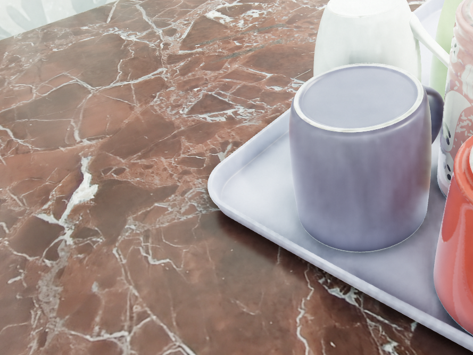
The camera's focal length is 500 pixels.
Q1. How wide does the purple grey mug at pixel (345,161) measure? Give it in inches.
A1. 3.2 inches.

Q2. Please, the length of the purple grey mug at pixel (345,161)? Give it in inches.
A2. 4.6 inches.

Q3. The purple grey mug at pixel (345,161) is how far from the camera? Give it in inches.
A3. 10.6 inches.

